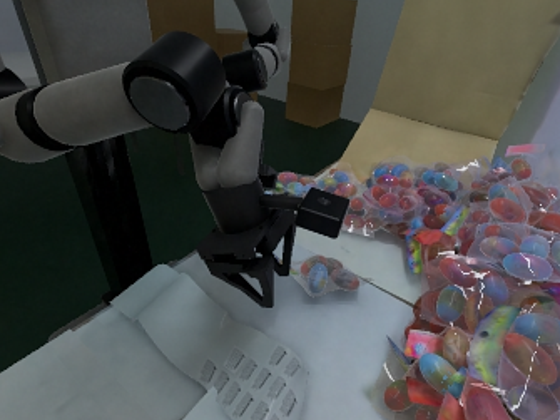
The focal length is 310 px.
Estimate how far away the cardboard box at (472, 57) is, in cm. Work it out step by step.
True size ≈ 33.6 cm
Endpoints: (398, 20), (529, 86)
Size in pixels = √((529 − 398)² + (86 − 20)²) = 147 px
Distance = focal length × true size ÷ size in pixels = 310 × 33.6 ÷ 147 = 70.9 cm
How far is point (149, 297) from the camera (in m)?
0.44
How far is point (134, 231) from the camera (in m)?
0.86
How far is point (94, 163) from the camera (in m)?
0.69
